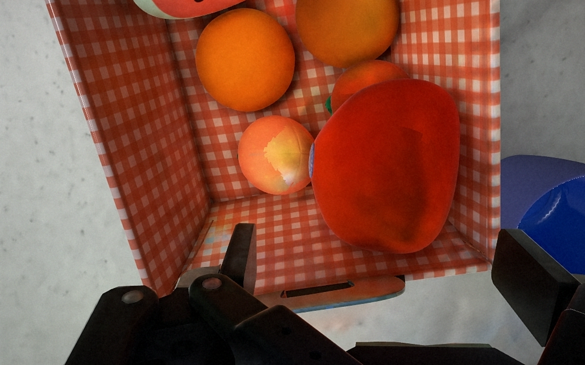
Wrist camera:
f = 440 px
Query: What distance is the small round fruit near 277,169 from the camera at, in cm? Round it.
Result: ~24 cm.
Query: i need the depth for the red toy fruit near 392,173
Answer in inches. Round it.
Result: ~7 in.
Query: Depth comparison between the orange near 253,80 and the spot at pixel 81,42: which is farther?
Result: The orange near 253,80.
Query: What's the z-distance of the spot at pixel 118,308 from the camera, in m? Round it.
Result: ~0.10 m.
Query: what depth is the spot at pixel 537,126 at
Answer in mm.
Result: ~286 mm.
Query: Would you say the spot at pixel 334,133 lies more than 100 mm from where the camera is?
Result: Yes.
